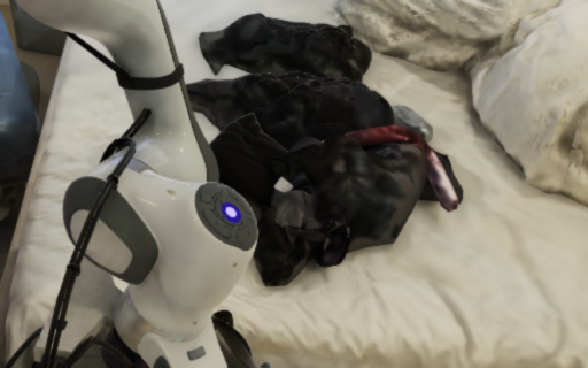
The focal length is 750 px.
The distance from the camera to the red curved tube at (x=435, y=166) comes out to 1.37 m.
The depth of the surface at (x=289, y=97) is 1.43 m.
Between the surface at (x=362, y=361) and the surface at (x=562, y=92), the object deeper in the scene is the surface at (x=562, y=92).
